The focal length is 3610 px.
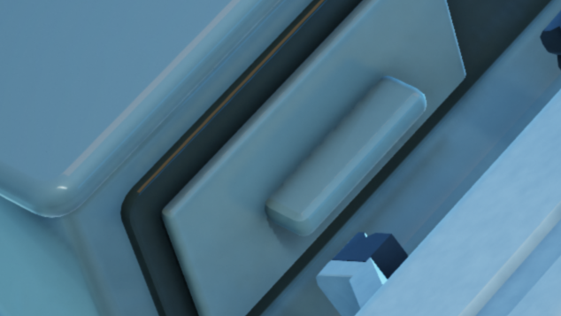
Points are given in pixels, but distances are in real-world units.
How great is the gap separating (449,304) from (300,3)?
147 mm

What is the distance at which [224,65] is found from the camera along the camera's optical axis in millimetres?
857

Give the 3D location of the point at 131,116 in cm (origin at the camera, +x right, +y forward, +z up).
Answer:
(-3.5, 83.5, 1.0)

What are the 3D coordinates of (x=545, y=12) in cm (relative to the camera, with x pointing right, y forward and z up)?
(7.1, 95.9, 3.9)

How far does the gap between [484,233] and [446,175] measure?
0.173m

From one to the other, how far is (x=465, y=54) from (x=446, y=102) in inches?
0.53

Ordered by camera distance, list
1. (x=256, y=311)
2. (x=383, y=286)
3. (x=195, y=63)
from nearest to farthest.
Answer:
(x=383, y=286)
(x=195, y=63)
(x=256, y=311)

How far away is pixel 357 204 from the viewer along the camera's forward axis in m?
0.919

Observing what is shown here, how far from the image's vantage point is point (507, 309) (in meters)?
0.733

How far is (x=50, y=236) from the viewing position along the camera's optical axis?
2.777 ft

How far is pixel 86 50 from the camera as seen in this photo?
85.1 cm

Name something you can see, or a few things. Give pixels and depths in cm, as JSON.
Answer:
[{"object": "washing machine soap drawer", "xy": [279, 214], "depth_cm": 87.5}]

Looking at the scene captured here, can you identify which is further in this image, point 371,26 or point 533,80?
point 533,80

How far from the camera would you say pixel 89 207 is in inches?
32.97

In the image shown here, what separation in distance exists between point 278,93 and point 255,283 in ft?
0.166

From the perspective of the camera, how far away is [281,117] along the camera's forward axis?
0.870 m

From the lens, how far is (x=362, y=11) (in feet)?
2.891

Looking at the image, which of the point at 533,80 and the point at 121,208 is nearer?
the point at 121,208
